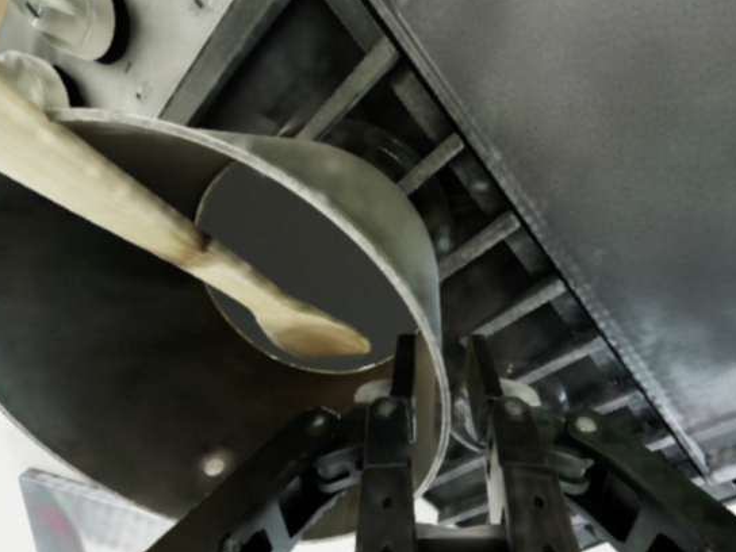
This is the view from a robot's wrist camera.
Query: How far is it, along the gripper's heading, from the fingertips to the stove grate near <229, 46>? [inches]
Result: Close to 4.4 inches.
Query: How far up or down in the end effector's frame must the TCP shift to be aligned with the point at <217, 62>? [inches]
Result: For the arm to point straight at the point at <217, 62>, its up/down shift in the gripper's own frame is 4.7 inches up.
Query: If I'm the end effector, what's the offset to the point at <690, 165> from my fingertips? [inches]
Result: 5.8 inches to the right, 2.6 inches up and 3.5 inches forward from the fingertips.
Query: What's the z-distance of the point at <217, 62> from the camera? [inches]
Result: It's about 7.4 inches away.
